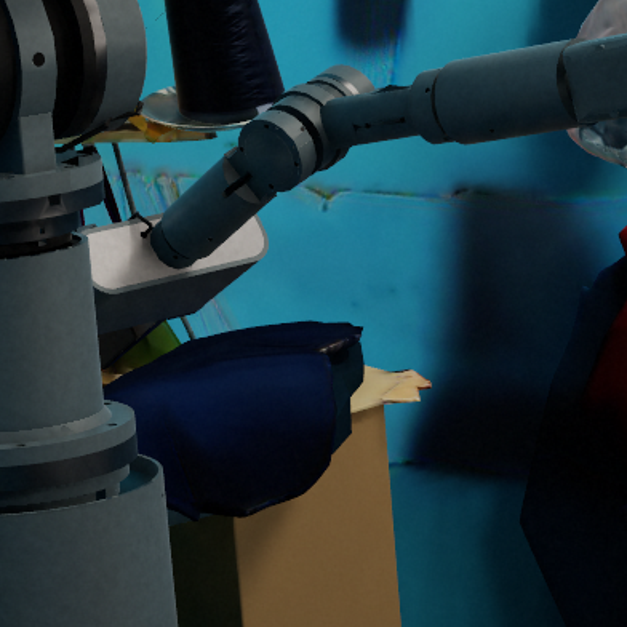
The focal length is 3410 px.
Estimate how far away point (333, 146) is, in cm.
218.4
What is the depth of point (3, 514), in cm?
192.3
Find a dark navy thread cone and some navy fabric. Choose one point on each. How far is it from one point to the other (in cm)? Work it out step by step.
Dark navy thread cone: pixel (216, 64), depth ≈ 270.2 cm
Navy fabric: pixel (213, 399), depth ≈ 247.6 cm
Gap across the image ≈ 26.1 cm
Depth gap = 270.2 - 247.6 = 22.6 cm
Straight-line distance = √(gap across the image² + depth gap²) = √(26.1² + 22.6²) = 34.5 cm
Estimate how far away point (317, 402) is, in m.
2.492
